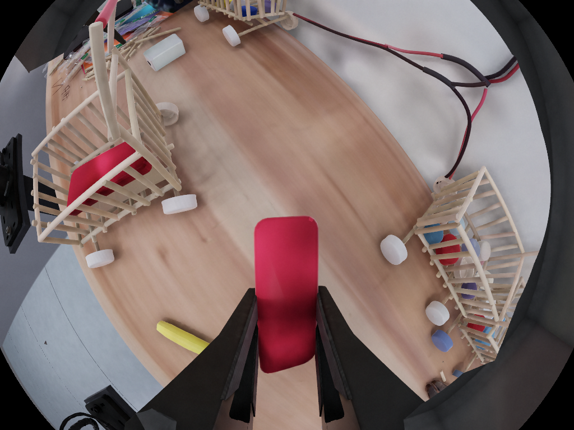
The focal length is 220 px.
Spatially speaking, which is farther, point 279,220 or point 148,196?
point 148,196

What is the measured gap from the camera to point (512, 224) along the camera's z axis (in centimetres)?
13.7

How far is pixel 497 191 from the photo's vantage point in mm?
140

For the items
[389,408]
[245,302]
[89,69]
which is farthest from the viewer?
[89,69]

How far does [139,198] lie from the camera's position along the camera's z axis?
14.1 centimetres

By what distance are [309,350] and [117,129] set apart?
12.9 centimetres

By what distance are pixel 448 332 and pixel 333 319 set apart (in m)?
0.24

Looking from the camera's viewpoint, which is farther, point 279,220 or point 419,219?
point 419,219

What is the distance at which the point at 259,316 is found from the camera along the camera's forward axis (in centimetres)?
8.7

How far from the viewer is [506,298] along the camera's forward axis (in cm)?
12.4

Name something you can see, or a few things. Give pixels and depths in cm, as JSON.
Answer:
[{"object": "stick cart", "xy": [156, 134], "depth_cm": 14.3}, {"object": "red-topped block", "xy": [290, 290], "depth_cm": 8.7}, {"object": "white box", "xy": [165, 49], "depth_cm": 18.7}, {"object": "packaging", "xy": [126, 27], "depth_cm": 19.5}]

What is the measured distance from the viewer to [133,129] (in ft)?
0.33

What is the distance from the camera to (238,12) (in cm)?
16.9

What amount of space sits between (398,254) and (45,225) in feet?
1.02

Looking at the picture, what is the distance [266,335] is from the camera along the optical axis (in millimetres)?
85

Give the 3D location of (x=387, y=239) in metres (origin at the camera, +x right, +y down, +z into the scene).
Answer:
(0.095, 0.023, 0.192)

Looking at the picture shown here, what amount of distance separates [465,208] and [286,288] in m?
0.14

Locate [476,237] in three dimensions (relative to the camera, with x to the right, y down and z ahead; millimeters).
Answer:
(220, 26, 185)
